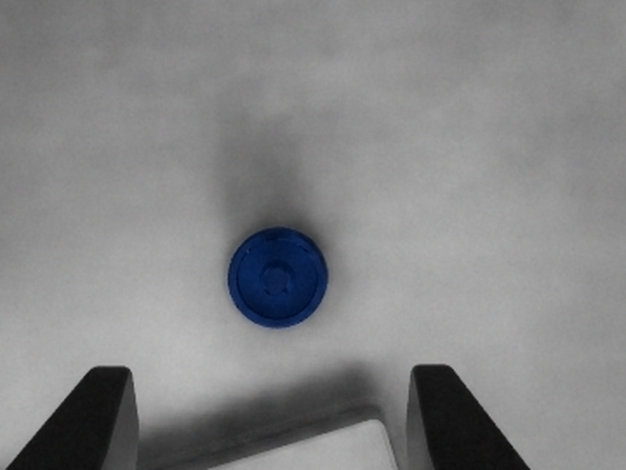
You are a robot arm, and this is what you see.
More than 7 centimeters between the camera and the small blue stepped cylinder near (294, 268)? yes
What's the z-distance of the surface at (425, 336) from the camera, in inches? approx. 5.8 inches
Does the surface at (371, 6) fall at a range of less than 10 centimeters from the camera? no
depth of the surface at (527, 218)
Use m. approx. 0.148 meters
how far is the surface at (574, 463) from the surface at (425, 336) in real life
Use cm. approx. 2.9 centimeters
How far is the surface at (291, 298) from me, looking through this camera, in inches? approx. 5.3 inches
